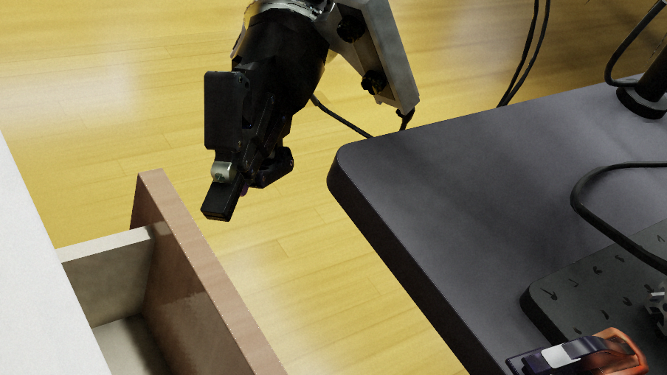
Tell me which of the spot at pixel 134,141 and the spot at pixel 420,256 is more distant from the lens.
the spot at pixel 134,141
the spot at pixel 620,298 or the spot at pixel 277,239 nearer to camera
the spot at pixel 620,298
In this image, is the spot at pixel 145,356 over 30 centimetres away from the camera? Return a boolean.
true
Work out how far the spot at pixel 371,270 is from the camera's viewpoint. Measure in centimetres. Roughly is fine. Don't use digits.
one hundred sixty centimetres
In this picture, how far from the camera is the spot at pixel 319,198, in centimetres? Roughly is fine. Don't use digits.
one hundred seventy-two centimetres
